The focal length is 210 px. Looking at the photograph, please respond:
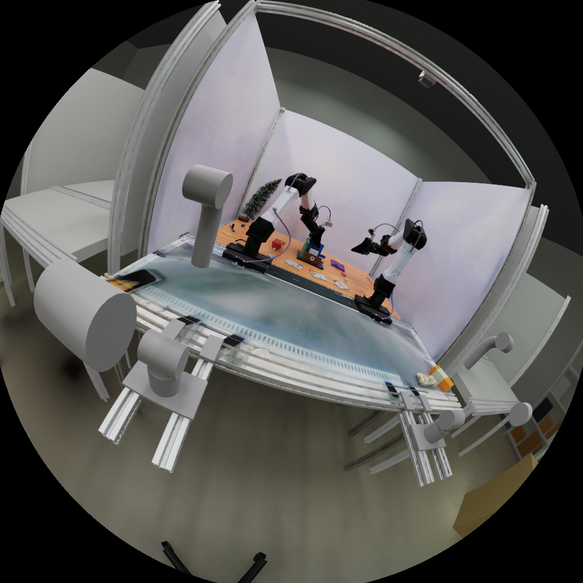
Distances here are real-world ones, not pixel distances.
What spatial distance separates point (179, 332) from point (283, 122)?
61.98 inches

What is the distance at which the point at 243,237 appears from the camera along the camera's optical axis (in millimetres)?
1082

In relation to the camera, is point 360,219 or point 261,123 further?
point 360,219

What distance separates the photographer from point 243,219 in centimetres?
137.8

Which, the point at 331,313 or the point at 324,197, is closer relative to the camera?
the point at 331,313

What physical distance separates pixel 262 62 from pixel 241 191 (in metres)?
0.94

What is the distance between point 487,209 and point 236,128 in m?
1.28

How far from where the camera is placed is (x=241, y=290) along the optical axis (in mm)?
622

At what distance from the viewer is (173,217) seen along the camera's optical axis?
65.7 cm

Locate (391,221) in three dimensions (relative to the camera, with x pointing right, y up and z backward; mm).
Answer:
(818, 572, -1486)

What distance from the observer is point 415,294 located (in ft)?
3.52

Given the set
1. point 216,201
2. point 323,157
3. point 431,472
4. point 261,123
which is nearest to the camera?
point 216,201

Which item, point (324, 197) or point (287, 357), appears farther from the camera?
point (324, 197)

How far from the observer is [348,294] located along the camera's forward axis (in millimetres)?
984

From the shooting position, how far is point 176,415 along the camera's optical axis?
241mm

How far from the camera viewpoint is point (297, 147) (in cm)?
127.4

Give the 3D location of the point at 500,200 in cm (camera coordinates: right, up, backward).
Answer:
(99.1, 43.1, -55.3)

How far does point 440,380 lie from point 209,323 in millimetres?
799

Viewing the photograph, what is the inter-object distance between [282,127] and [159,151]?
1.16 m

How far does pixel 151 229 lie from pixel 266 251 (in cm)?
58.0

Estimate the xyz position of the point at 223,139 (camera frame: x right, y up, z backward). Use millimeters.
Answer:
(-294, 656, -696)

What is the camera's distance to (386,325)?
2.816ft

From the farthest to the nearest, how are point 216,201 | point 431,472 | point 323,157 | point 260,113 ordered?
1. point 323,157
2. point 260,113
3. point 431,472
4. point 216,201
